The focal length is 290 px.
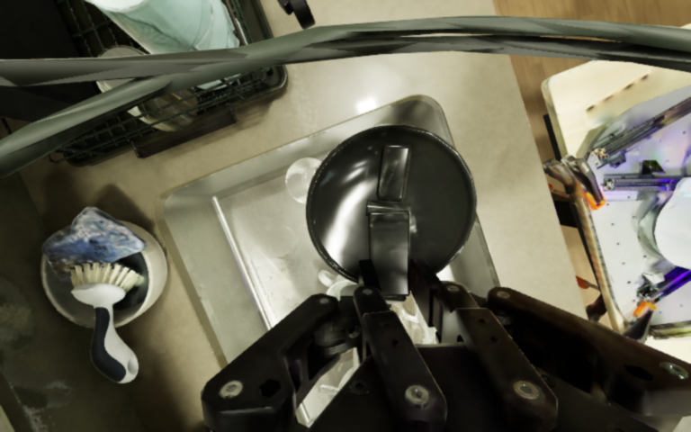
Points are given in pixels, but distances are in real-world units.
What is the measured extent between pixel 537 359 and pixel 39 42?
1.535ft

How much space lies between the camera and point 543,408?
0.061 meters

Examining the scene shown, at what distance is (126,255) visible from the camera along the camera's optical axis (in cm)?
32.6

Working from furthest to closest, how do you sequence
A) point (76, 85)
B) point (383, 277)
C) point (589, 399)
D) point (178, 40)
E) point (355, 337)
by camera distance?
point (76, 85), point (178, 40), point (383, 277), point (355, 337), point (589, 399)

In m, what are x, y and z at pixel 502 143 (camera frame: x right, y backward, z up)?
(0.194, -0.353, 0.089)

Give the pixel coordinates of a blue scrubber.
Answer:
(81, 245)

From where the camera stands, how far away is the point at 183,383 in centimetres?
39.5

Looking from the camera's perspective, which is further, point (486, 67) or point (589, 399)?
point (486, 67)

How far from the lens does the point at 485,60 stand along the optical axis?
13.49 inches

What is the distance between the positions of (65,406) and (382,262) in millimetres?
423

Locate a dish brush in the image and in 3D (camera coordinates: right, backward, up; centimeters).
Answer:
(104,355), at (-27.0, -32.0, -15.6)

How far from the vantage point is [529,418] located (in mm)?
60

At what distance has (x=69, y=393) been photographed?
334 mm

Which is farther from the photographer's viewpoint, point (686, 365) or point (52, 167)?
point (52, 167)

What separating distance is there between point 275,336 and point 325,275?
42.0 cm

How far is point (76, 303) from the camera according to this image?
357 millimetres

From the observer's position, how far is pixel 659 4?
1.169 metres

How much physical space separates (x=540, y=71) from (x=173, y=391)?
1584mm

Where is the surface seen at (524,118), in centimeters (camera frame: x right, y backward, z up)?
(21.8, -34.9, 11.9)
